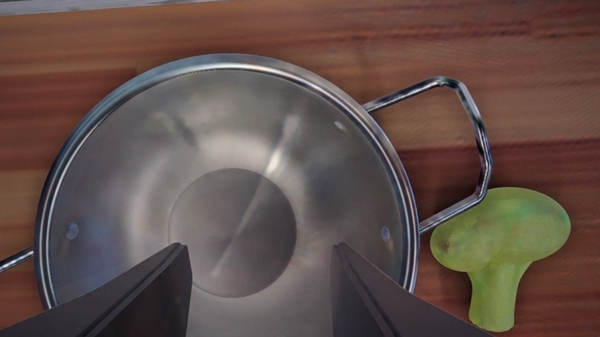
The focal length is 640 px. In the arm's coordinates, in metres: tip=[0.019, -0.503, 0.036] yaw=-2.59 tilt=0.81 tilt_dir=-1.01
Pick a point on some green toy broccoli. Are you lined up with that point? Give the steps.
Green toy broccoli: at (530, 217)
Where the gripper would land if lowered straight down: (270, 229)
Offset right in the image: about 0.068 m
Offset up in the image: about 0.005 m
Image right, in the arm's axes = (cos(yaw), sin(yaw)) = (cos(-2.59), sin(-2.59)) = (-0.852, -0.524)
Image up, in the arm's axes = (-sin(yaw), cos(yaw)) = (0.524, -0.852)
Move = offset right * image right + offset up * image up = 0.068 * (-0.852, -0.524) + 0.005 * (0.524, -0.852) = (-0.055, -0.040) m
Goal = tip + move = (0.019, -0.503) + (-0.055, -0.040) = (-0.036, -0.543) m
Length of the move = sqrt((-0.055)^2 + (-0.040)^2) = 0.068 m
Lined up (within 0.02 m)? 0.068 >= 0.02, so no
